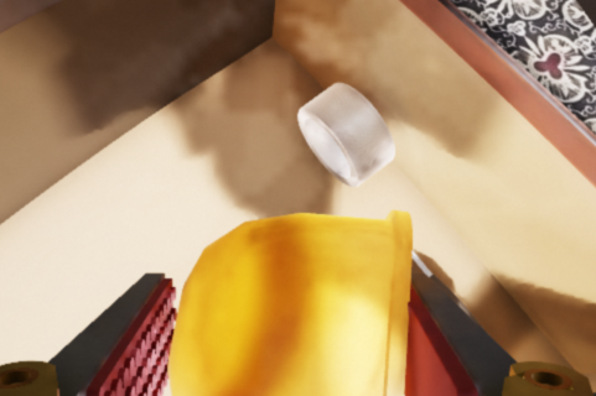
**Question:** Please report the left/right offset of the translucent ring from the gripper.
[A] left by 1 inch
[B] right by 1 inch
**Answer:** [B]

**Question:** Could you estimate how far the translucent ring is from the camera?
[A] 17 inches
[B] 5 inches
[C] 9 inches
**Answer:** [C]

